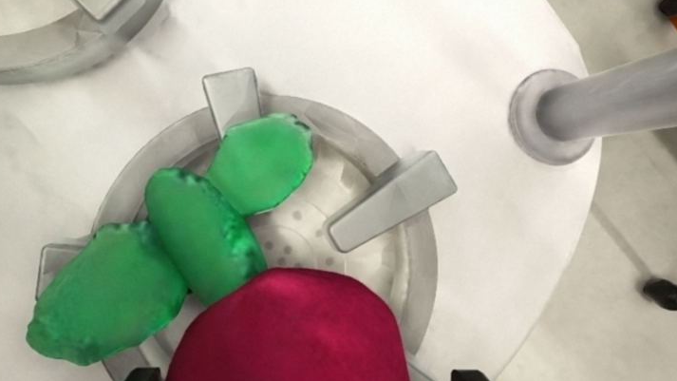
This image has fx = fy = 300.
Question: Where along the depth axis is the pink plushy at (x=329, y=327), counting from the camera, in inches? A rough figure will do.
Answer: Looks like 3 in.

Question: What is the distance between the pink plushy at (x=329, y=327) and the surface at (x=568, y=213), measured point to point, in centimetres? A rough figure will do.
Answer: Roughly 14 cm.

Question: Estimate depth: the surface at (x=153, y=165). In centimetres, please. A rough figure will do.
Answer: Close to 10 cm.

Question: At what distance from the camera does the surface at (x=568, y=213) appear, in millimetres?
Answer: Roughly 160 mm.

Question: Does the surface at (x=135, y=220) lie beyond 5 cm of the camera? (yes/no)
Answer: yes

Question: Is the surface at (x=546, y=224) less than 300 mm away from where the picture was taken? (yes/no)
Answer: yes

